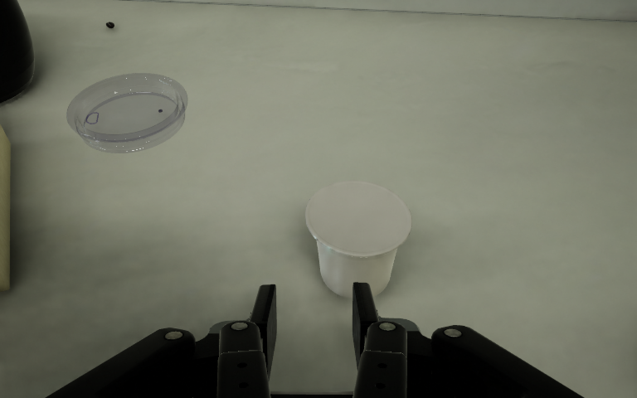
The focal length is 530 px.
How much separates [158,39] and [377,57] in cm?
19.3

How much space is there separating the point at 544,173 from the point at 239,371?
0.905ft

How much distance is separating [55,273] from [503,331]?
9.22 inches

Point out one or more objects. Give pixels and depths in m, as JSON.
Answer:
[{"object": "white small cup", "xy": [355, 215], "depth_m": 0.250}, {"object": "clear lid", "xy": [128, 104], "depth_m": 0.384}]

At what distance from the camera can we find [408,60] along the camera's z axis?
441 mm

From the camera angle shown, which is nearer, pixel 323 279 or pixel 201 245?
pixel 323 279

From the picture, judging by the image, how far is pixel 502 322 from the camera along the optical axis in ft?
0.859

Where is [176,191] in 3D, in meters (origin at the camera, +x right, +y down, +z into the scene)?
(-0.088, -0.004, 0.328)

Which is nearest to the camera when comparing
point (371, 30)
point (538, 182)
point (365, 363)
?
point (365, 363)

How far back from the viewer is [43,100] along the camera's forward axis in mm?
399

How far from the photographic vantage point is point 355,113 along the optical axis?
0.388 metres

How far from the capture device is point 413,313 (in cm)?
26.6

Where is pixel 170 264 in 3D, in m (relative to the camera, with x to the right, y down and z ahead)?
(-0.080, 0.035, 0.288)

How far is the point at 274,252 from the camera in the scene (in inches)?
11.56

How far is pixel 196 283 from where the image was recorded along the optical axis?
0.915 feet

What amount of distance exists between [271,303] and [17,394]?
138 millimetres

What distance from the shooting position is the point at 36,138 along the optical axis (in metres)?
0.366
